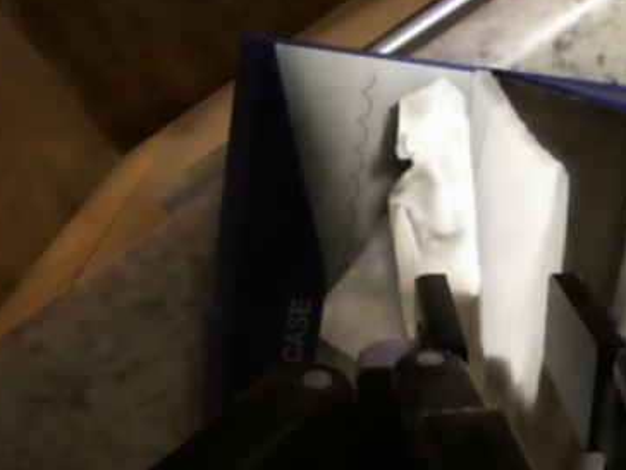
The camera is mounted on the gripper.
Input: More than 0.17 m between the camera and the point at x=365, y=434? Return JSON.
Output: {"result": false}
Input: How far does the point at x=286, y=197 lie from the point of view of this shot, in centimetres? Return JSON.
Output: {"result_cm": 22.3}
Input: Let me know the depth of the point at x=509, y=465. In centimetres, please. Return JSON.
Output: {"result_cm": 9.2}
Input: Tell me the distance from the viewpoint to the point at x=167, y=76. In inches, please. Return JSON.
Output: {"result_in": 42.2}
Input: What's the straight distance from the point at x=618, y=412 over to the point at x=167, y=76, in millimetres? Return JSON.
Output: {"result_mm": 1005}
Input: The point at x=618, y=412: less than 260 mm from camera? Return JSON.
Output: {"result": true}
